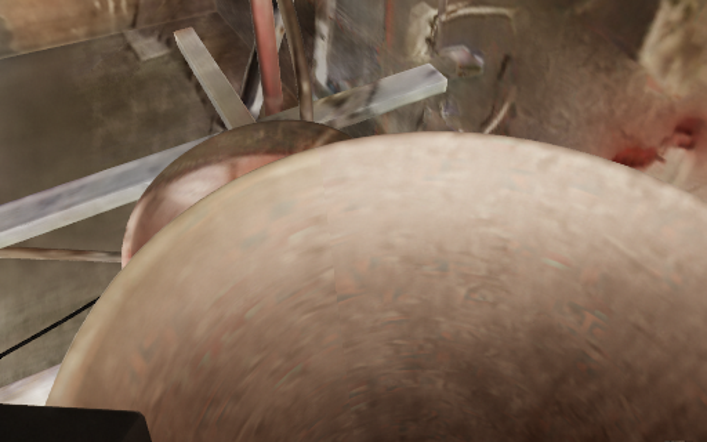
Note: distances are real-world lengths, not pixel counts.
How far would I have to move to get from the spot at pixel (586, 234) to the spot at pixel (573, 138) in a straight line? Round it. 94 centimeters
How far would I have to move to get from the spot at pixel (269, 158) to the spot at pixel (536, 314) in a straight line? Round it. 33 centimeters
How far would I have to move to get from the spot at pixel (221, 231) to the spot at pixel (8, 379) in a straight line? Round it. 174 centimeters
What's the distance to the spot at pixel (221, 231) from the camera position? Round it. 28 centimeters
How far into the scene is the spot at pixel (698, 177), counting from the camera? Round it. 94 centimeters
